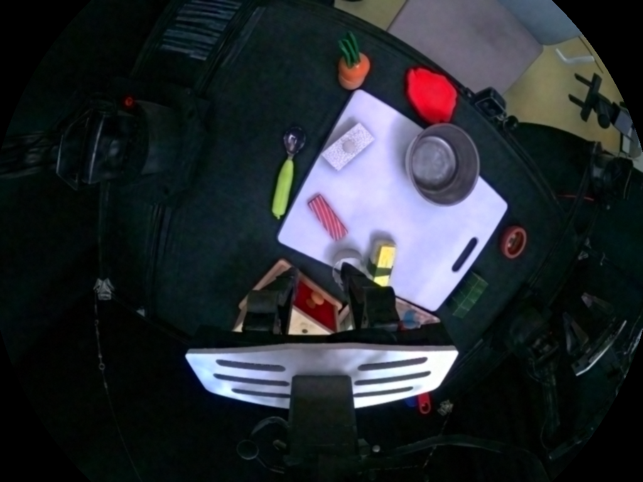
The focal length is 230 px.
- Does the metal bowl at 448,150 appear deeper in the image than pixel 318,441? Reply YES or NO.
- YES.
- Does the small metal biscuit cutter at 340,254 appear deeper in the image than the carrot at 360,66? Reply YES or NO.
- YES.
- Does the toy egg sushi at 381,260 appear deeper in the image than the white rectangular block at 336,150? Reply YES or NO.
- YES.
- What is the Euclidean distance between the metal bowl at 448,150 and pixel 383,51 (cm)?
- 19.3 centimetres.
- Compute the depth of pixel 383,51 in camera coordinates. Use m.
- 0.263 metres.
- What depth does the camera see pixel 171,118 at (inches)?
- 10.1 inches.
